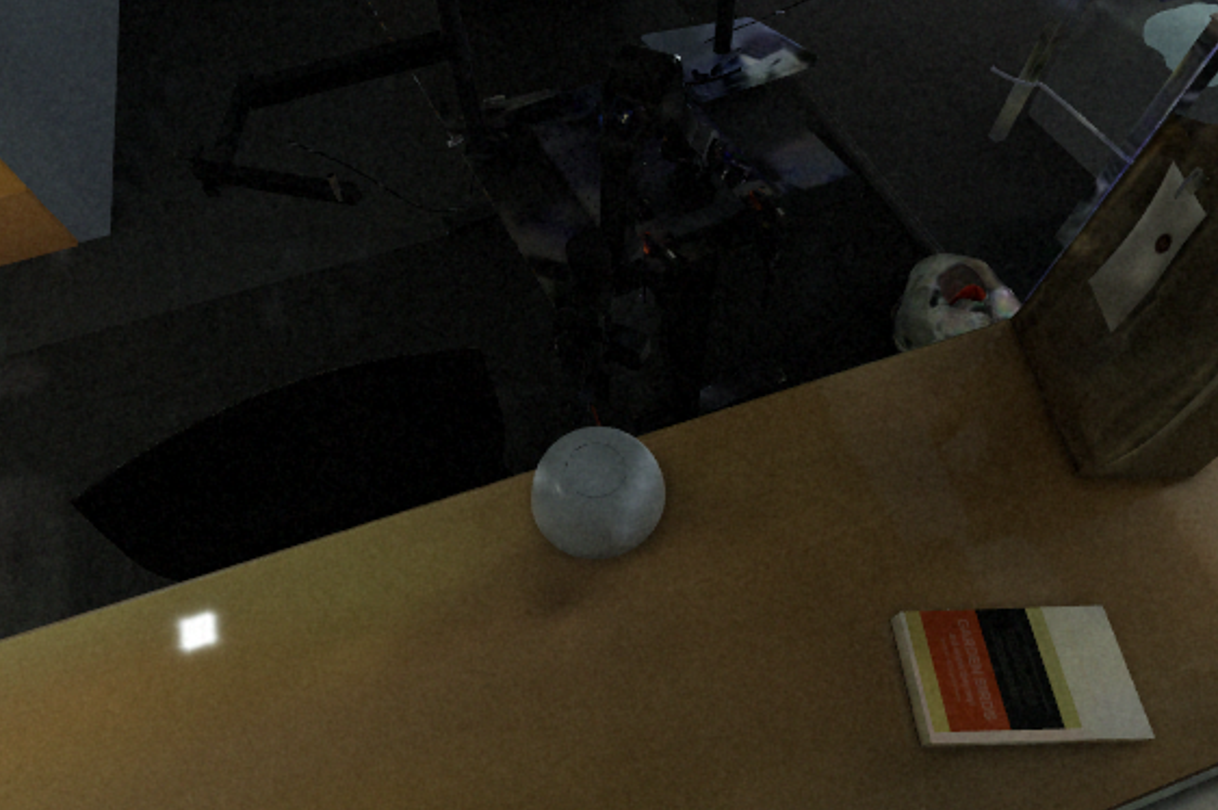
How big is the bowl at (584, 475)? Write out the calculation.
Actual size ≈ 16.0 cm
Edge pixels: (530, 492), (664, 492)
Size in the image = 664 - 530 = 134 px
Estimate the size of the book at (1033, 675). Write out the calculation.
Actual size ≈ 22.0 cm
Edge pixels: (904, 679), (1128, 673)
Size in the image = sqrt((1128 - 904)^2 + (679 - 673)^2) = 224 px
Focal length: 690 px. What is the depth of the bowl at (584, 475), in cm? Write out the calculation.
Depth = focal length * actual size / size in the image = 690 * 16.0 / 134 = 82.4 cm
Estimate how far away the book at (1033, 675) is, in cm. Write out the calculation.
Depth = focal length * actual size / size in the image = 690 * 22.0 / 224 = 67.8 cm
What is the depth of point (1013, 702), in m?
0.690
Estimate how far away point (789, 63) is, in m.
1.346
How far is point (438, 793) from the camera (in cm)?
70.6
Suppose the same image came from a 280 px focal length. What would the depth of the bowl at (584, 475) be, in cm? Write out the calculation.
Depth = focal length * actual size / size in the image = 280 * 16.0 / 134 = 33.4 cm
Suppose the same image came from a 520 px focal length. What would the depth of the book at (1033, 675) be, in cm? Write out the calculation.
Depth = focal length * actual size / size in the image = 520 * 22.0 / 224 = 51.1 cm
